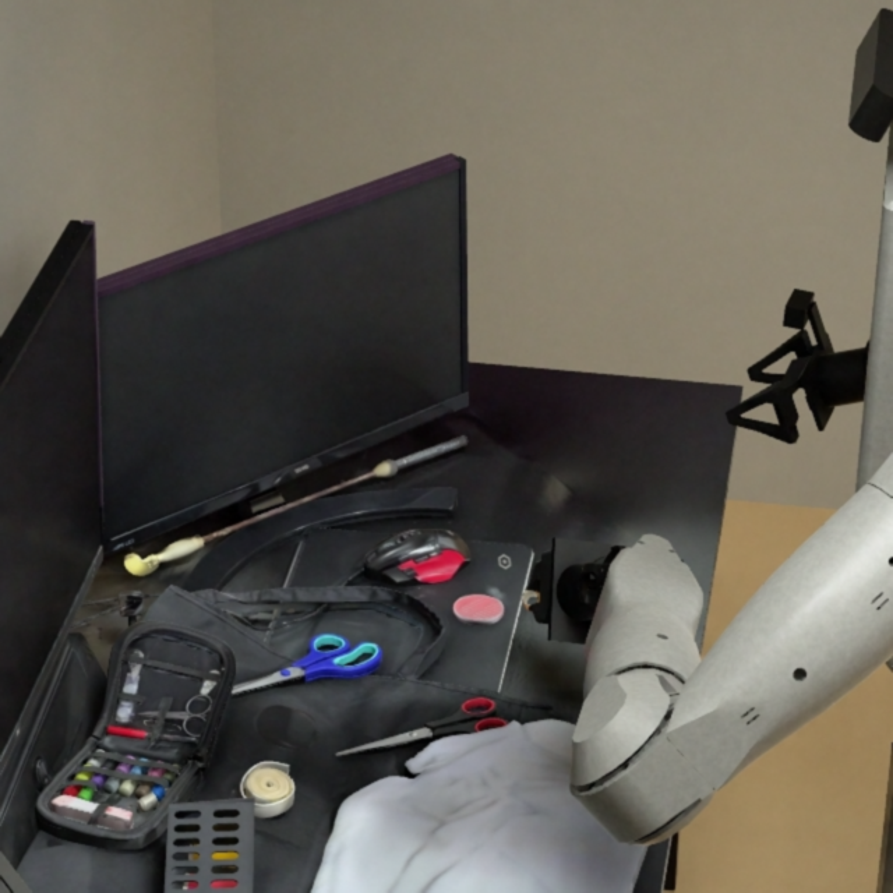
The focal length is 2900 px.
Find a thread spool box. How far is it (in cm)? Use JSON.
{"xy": [230, 823], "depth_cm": 265.9}
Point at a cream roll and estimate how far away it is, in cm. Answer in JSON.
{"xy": [275, 784], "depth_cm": 279.1}
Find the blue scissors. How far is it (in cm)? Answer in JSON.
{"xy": [316, 666], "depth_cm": 298.3}
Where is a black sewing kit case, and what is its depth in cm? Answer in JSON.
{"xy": [162, 684], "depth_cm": 285.4}
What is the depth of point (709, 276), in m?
4.480
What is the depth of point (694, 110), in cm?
433.9
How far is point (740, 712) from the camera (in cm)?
227.7
